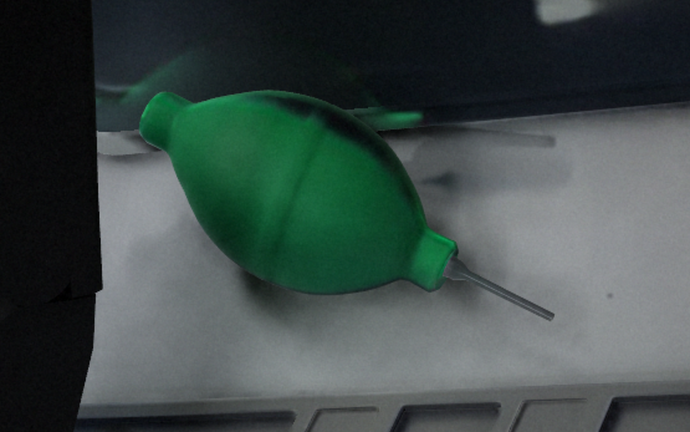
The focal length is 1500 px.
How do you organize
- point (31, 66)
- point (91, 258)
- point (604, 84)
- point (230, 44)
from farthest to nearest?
point (230, 44) > point (604, 84) > point (91, 258) > point (31, 66)

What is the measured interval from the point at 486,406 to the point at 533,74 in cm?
11.8

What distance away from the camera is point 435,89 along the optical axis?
0.498 metres

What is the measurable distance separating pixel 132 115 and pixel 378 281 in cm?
11.7

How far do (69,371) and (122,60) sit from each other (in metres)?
0.173

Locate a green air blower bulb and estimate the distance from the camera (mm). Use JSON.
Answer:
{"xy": [341, 214], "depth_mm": 435}

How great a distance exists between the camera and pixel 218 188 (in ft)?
1.459

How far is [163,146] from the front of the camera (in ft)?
1.550

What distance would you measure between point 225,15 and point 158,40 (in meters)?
0.025

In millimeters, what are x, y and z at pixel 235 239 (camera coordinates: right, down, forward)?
(-33, 7, 447)

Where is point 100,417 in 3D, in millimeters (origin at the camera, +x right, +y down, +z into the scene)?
(-74, 61, 456)

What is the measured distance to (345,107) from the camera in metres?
0.500

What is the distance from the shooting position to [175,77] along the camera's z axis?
0.518 meters

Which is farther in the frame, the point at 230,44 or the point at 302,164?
the point at 230,44

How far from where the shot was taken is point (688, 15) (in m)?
0.500

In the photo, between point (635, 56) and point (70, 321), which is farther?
point (635, 56)

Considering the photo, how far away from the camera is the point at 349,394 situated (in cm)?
44.8

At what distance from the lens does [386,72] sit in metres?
0.505
